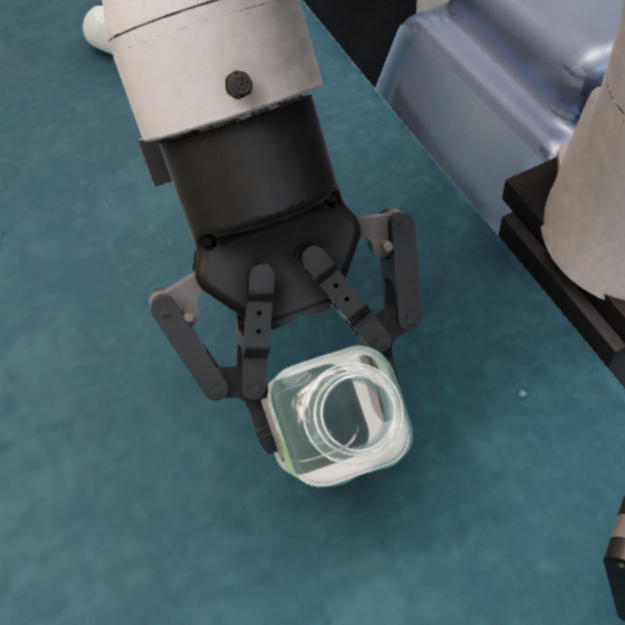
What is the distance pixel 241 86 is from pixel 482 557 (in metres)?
0.325

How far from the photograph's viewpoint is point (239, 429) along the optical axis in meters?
0.581

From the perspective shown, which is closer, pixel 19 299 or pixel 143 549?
pixel 143 549

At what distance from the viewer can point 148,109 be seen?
0.374 meters

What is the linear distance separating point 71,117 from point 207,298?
239 millimetres

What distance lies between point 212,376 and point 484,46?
21.51 inches

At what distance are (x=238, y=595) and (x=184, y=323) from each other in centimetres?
20.1

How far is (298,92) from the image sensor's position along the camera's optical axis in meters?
0.373

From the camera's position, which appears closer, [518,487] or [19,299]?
[518,487]

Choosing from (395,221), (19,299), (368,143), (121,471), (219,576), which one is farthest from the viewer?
(368,143)

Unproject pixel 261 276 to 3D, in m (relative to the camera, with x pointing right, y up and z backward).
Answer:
(-0.024, 0.017, -0.405)

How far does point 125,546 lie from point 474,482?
22.6 cm

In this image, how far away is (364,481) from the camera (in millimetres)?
555

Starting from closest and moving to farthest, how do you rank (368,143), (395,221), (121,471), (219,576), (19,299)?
(395,221)
(219,576)
(121,471)
(19,299)
(368,143)

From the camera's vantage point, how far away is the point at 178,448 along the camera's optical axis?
0.576 metres

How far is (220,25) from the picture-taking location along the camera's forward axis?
1.157ft

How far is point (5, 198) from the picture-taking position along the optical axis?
2.334ft

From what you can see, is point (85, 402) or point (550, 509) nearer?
point (550, 509)

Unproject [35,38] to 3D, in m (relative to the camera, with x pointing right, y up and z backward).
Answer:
(-0.264, 0.261, -0.822)

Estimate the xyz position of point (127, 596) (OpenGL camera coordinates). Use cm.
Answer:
(-11.3, -17.4, -52.3)

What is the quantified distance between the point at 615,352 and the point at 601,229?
0.290 ft

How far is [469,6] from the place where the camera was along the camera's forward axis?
2.712 ft

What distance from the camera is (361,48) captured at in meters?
0.973
